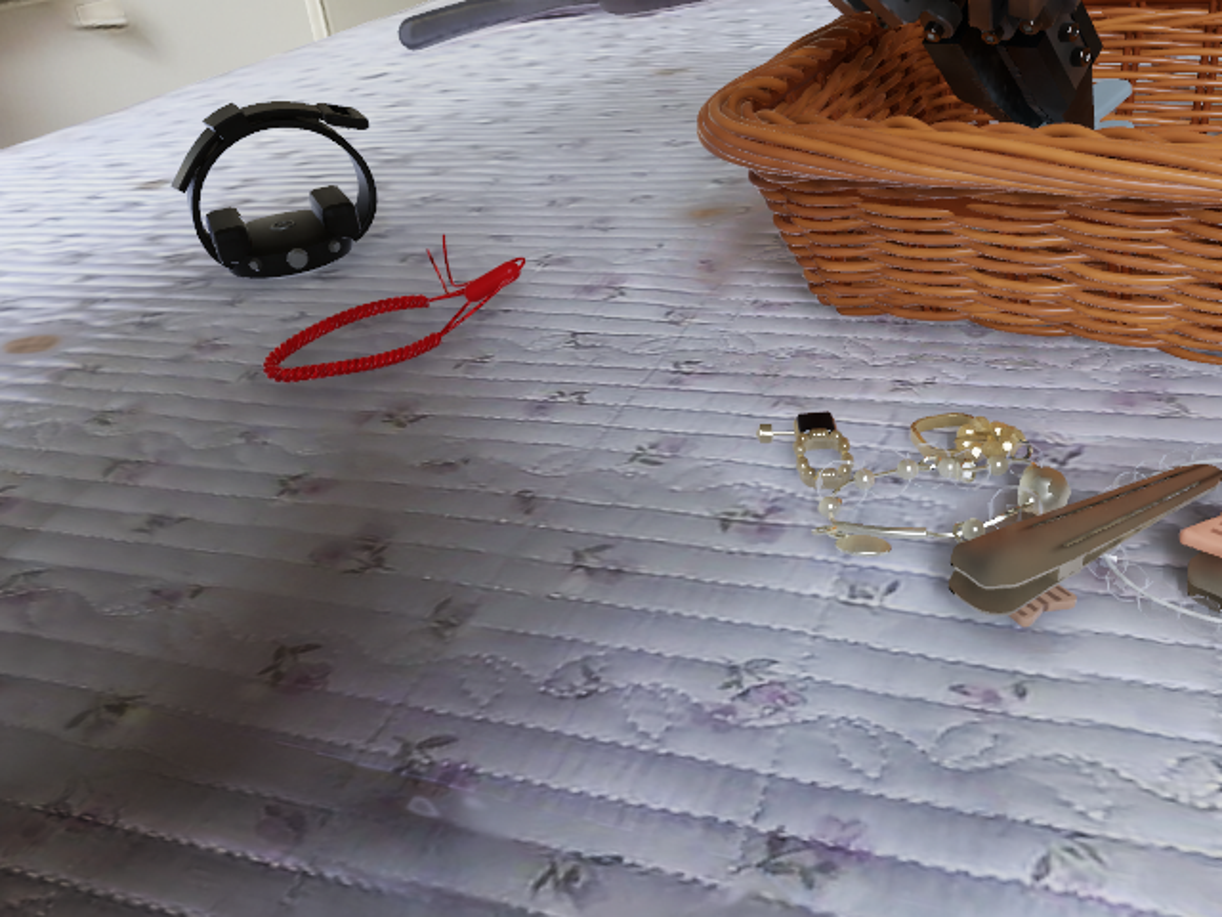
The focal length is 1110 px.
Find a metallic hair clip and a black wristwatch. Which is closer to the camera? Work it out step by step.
Metallic hair clip: pixel (1026, 564), depth: about 19.4 cm
Black wristwatch: pixel (262, 253), depth: about 40.6 cm
Comparison: 19.4 < 40.6
Answer: metallic hair clip
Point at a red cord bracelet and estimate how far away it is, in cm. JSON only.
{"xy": [487, 285], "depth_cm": 34.2}
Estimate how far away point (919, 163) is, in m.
0.260
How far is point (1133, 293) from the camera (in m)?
0.271
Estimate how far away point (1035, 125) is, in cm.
33.9
